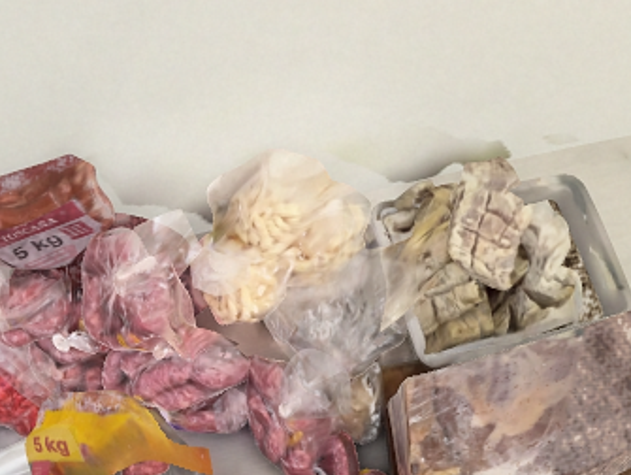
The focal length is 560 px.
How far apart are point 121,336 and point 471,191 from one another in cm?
57.7

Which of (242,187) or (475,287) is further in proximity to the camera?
(242,187)

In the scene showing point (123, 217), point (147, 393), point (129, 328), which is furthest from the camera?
point (123, 217)

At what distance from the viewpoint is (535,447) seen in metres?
0.62

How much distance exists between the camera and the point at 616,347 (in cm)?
67.5

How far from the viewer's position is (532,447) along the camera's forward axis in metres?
0.63

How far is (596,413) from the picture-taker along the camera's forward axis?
63.1 centimetres

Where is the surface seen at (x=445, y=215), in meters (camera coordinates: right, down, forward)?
(0.212, -0.036, 0.895)

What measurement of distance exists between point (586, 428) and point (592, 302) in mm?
283

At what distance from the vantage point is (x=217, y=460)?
2.752ft

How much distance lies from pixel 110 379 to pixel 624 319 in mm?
774

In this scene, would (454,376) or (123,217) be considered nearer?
(454,376)

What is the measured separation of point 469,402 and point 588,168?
662 millimetres

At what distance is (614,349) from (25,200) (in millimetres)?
867

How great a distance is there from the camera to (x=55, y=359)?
32.54 inches

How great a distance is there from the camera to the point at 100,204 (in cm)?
81.0

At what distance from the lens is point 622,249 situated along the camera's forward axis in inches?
38.39

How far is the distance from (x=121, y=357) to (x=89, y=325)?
7.6 cm

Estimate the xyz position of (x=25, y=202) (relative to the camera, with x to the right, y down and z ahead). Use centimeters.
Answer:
(-42.9, -5.7, 74.9)

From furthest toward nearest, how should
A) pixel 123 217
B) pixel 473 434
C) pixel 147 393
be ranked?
pixel 123 217 > pixel 147 393 > pixel 473 434

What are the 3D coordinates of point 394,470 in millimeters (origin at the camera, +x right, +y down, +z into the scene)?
(124, 351, 791)

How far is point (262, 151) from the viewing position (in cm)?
88.9

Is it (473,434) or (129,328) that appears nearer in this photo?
(473,434)
